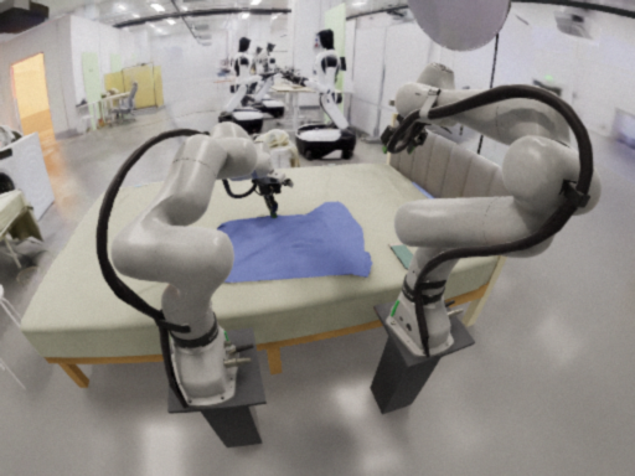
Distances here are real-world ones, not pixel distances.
**I'd like to know the distance between the spot at pixel (274, 361) and the spot at pixel (237, 351).**
About 49.6 centimeters

**Taking the spot at pixel (523, 185) as the reference, how far behind it is the blue cloth near (331, 237) in depth?**
About 89.8 centimeters

**If I'm looking through this camera, how far away is the spot at pixel (274, 361)?**
About 112.8 centimeters

**Which is at less depth: the spot at pixel (526, 94) or the spot at pixel (237, 351)?**
The spot at pixel (526, 94)

**So is the spot at pixel (112, 360) further from the camera than 70 centimeters, would you say? Reply YES or NO.**
YES

**How far does the spot at pixel (417, 311) lie from the point of view of this shot?**
About 70.9 centimeters

**Determine the distance from the blue cloth near (331, 237) to the spot at pixel (523, 185).**
About 92.6 centimeters

**Checking: how far is the spot at pixel (328, 207) from my camera right now?**
About 143.3 centimeters

